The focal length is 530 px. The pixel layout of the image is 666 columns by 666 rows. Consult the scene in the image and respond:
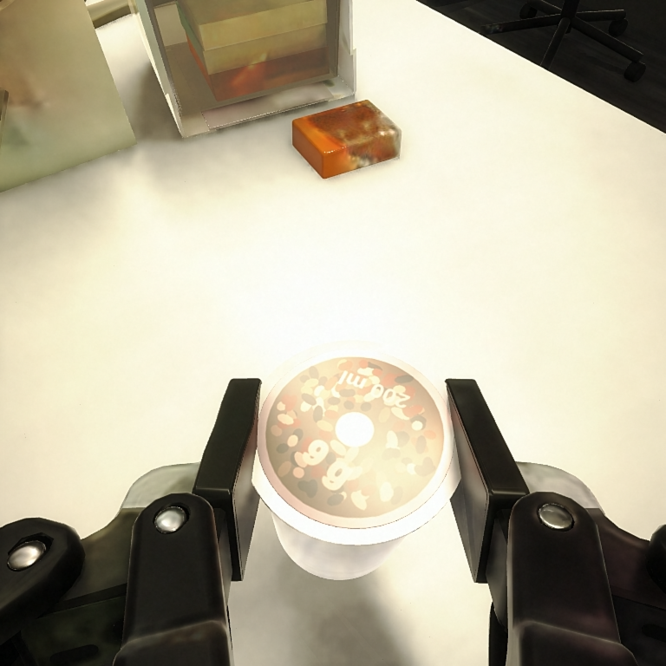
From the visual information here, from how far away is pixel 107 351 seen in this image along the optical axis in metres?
0.229

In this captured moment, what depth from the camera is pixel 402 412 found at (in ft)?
0.365

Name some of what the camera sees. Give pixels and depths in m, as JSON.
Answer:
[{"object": "small cup", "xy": [329, 404], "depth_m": 0.113}]

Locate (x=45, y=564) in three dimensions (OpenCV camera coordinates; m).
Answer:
(-0.038, 0.031, 0.070)

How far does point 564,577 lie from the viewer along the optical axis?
0.068m

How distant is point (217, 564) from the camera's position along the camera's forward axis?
0.231 feet

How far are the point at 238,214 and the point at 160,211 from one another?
0.043m

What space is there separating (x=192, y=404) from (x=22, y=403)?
70mm

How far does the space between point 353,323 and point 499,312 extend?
65 millimetres

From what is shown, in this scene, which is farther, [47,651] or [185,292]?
[185,292]

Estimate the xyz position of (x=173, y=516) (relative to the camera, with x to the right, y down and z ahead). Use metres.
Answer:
(-0.023, 0.027, 0.077)

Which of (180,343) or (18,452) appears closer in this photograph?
(18,452)

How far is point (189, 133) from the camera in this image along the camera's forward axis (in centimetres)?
32.4

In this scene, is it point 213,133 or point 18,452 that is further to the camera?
point 213,133

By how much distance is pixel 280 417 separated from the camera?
0.364ft

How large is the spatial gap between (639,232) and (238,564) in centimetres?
25.6

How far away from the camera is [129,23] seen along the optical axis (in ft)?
1.391

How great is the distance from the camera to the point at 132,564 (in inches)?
2.77
